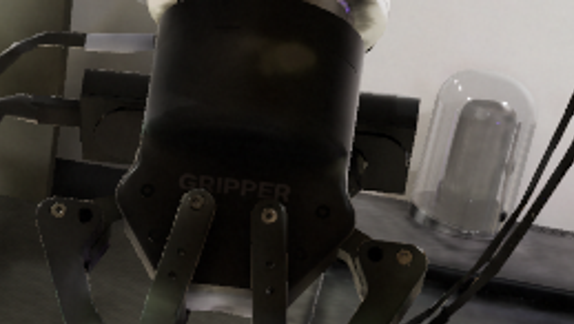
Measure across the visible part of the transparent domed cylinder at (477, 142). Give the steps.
Real size: about 18.1 cm
Edges: (454, 237), (495, 71)
Apparent size = sqrt((495 - 454)^2 + (237 - 71)^2) = 171 px
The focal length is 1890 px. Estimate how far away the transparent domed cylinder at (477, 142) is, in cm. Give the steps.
Distance from the camera = focal length * real size / apparent size = 1890 * 18.1 / 171 = 200.1 cm
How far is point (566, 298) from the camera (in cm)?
193.8
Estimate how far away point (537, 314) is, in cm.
193.5
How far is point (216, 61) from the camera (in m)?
0.639
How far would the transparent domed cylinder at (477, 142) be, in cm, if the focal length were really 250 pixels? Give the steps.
Distance from the camera = focal length * real size / apparent size = 250 * 18.1 / 171 = 26.5 cm
